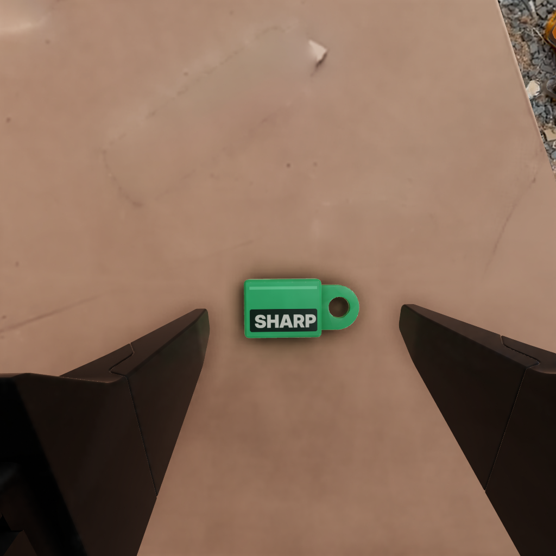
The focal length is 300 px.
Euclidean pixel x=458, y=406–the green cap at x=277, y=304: 72 mm.
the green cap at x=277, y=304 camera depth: 128 mm.
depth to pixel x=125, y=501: 62 mm.
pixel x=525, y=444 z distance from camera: 62 mm.
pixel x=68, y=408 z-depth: 47 mm.
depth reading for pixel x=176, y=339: 83 mm.
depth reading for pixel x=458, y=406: 82 mm.
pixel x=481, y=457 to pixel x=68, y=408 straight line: 92 mm.
